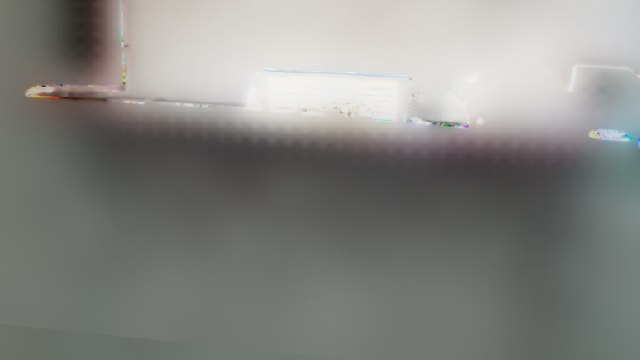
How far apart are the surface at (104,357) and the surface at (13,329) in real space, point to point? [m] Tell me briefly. Approximately 0.18 m.
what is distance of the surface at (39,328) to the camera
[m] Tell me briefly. That's 2.19 m.
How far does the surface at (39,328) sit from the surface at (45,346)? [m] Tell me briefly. Close to 0.04 m.
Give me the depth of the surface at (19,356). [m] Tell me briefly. Estimated at 2.21 m.
